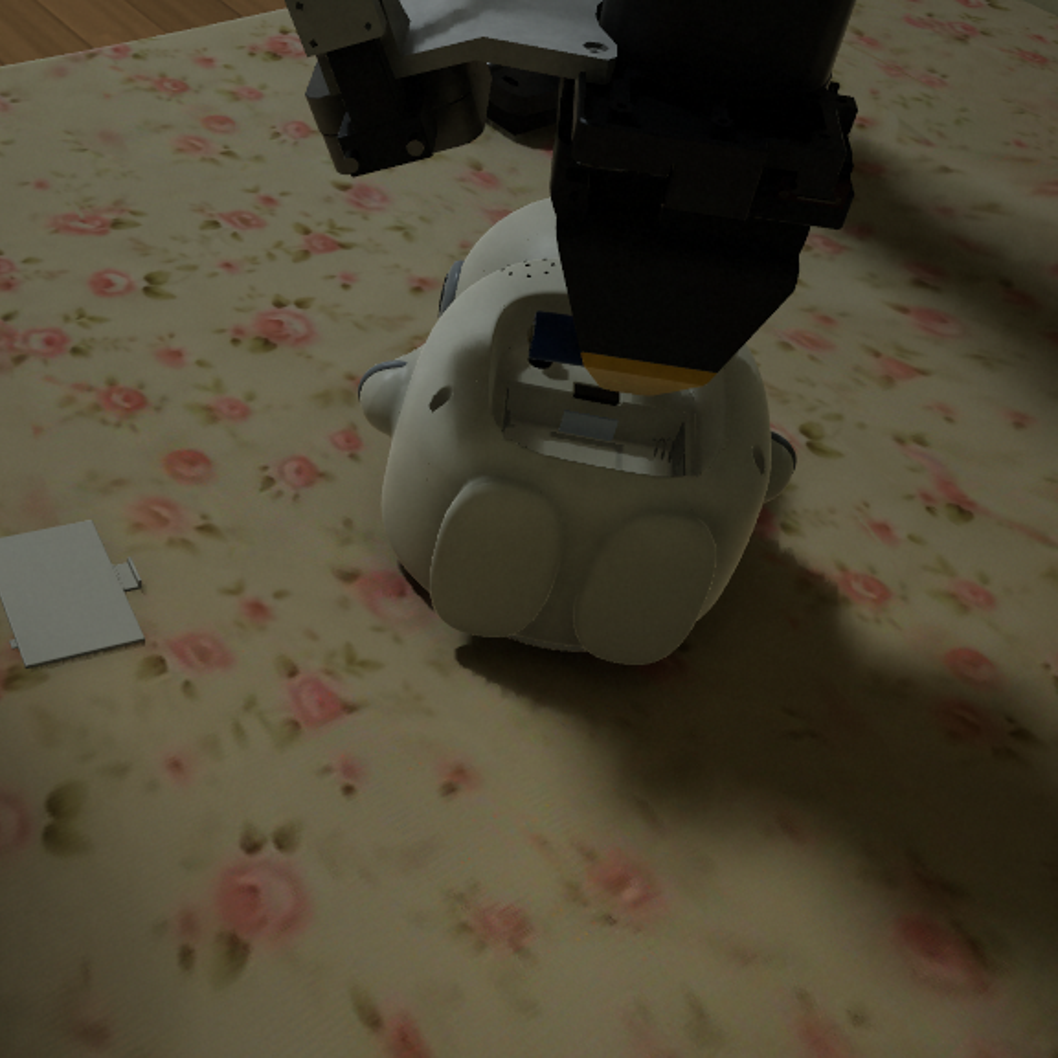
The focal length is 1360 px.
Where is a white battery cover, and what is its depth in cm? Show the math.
Position in the image: (78, 597)
Edge pixels: (2, 605), (139, 573)
Size in pixels = sqrt((139 - 2)^2 + (605 - 573)^2) = 141 px
True size ≈ 4.3 cm
Distance from the camera = focal length * true size / size in pixels = 1360 * 4.3 / 141 = 41.5 cm
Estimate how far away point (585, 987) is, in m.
0.345
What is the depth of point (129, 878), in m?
0.353
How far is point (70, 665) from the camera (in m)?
0.403
